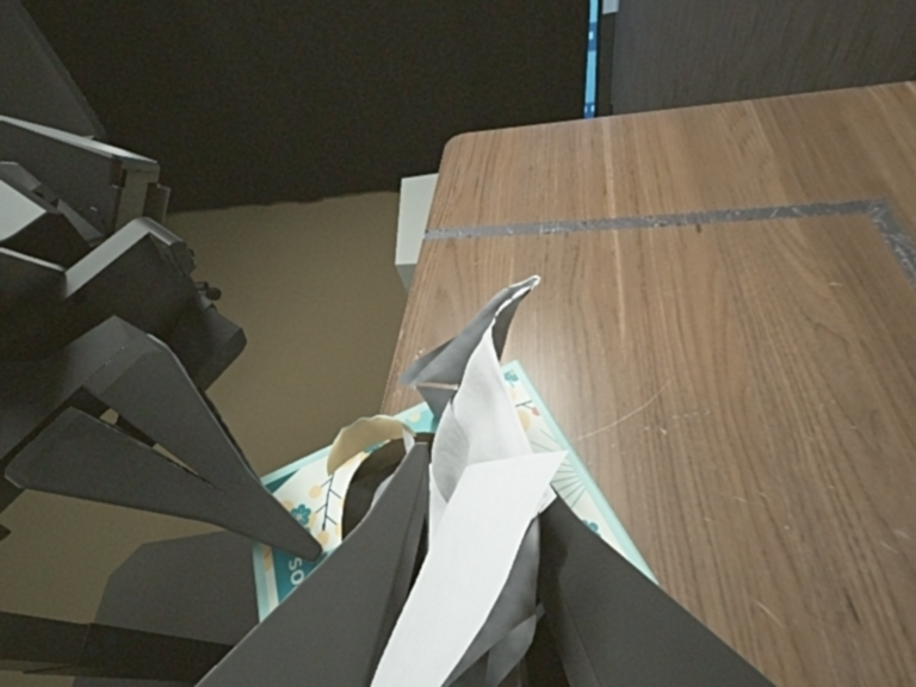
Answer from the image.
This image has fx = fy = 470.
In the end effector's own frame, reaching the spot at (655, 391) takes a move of 6.5 inches to the right, 6.1 inches down and 9.3 inches forward.
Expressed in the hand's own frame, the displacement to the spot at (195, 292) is 4.0 inches to the left, 0.1 inches up and 3.5 inches forward.
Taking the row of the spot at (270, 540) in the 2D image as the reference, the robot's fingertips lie above it.
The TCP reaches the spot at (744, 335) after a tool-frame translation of 9.7 inches to the right, 4.8 inches down and 10.6 inches forward.
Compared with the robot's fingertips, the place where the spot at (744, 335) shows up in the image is higher.
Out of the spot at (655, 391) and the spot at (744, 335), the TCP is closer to the spot at (655, 391).
